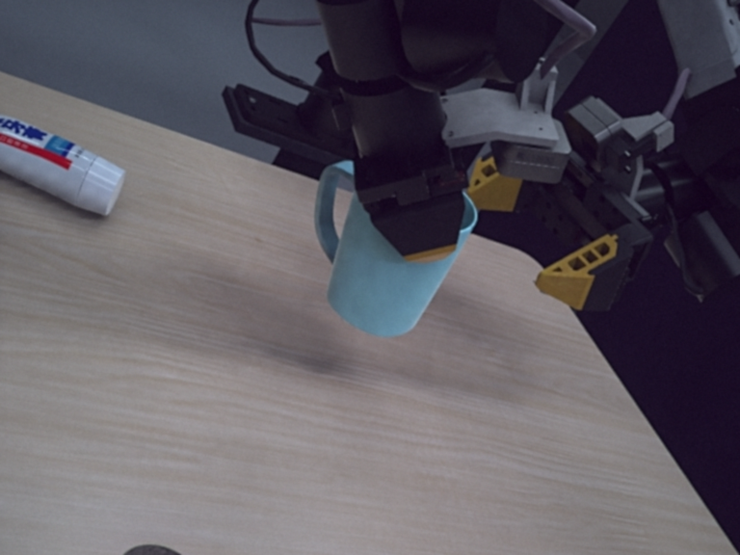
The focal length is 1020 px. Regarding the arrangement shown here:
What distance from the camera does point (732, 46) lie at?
2.623 feet

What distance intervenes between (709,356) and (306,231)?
1375 mm

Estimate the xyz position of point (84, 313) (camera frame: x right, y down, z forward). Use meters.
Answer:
(-0.189, 0.024, 0.674)

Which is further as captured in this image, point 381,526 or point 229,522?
point 381,526

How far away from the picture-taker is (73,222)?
29.61 inches

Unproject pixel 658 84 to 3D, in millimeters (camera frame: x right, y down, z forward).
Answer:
(678, -454, 2399)

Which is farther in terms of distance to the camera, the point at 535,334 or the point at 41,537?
the point at 535,334

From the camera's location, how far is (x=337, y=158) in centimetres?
110.3

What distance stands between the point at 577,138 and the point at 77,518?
0.45m

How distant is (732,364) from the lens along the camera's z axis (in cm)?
201.9

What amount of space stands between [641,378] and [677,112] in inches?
24.07

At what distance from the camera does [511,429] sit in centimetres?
84.8

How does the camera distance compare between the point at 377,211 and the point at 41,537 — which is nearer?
the point at 41,537

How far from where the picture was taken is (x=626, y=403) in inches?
39.71

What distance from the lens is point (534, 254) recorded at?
2595 mm

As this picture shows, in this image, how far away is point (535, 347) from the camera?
100.0 cm

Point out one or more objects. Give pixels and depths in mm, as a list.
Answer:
- white toothpaste tube [64, 171]: 744 mm

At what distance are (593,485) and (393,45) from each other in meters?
0.44
